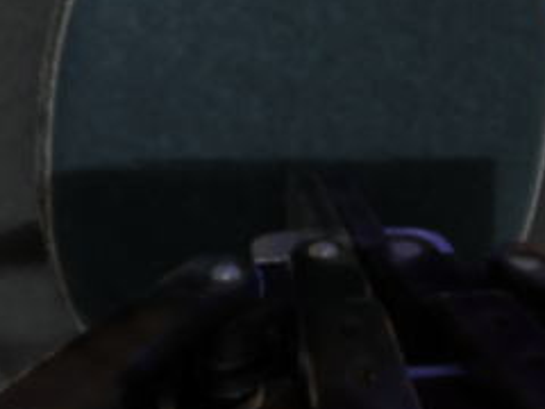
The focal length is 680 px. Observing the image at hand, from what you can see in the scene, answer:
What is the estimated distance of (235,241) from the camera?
20.6 cm

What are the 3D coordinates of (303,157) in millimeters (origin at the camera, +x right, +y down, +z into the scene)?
(7, -14, 203)

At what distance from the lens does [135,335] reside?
0.335ft

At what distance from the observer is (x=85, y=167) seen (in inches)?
7.23

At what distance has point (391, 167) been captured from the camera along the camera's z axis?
0.214 meters

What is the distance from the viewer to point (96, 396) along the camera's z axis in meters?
0.090

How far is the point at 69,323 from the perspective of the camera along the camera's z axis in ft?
0.893

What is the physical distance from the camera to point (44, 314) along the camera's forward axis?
267 mm

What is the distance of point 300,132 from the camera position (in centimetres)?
20.0

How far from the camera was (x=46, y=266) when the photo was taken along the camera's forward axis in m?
0.260
